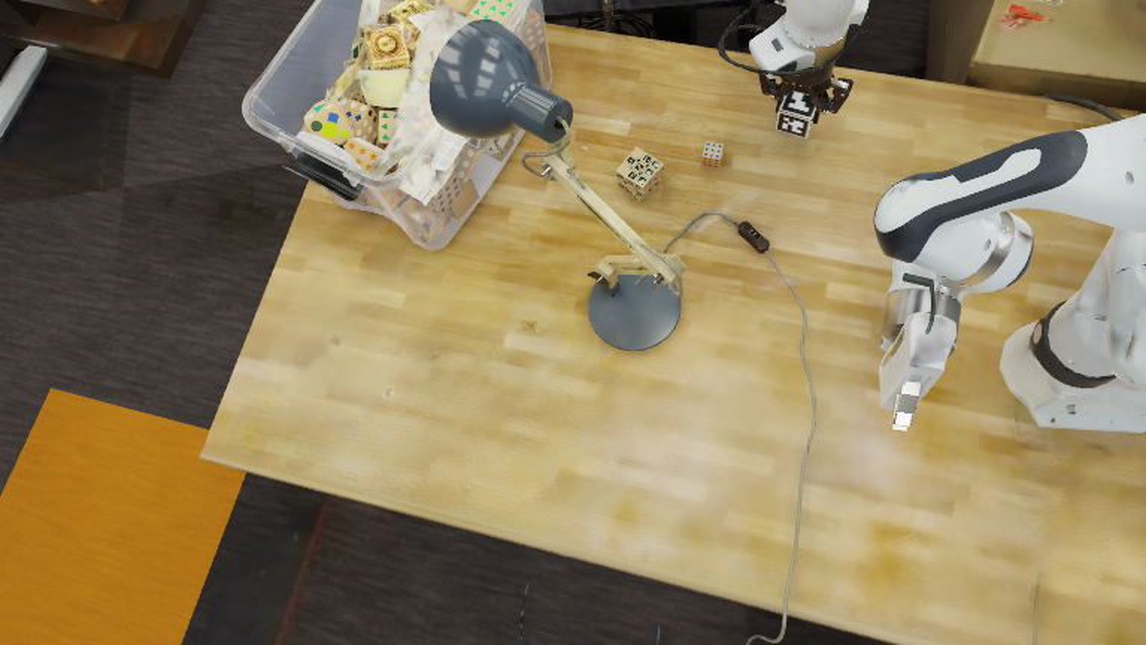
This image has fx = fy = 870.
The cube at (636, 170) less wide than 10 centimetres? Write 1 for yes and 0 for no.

1

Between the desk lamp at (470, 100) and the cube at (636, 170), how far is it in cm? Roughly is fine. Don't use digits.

forty-two centimetres

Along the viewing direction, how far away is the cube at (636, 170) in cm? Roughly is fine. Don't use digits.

one hundred forty-two centimetres

